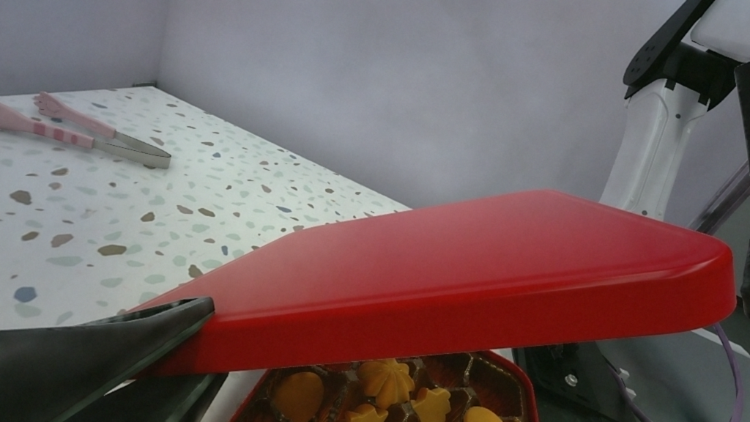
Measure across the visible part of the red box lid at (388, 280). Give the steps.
Actual size: about 17.5 cm
Edges: (145, 302), (731, 250)
Size in pixels = sqrt((731 - 145)^2 + (302 - 250)^2) = 588 px
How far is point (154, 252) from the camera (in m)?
0.346
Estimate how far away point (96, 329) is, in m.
0.071
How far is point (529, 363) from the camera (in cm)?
39.8
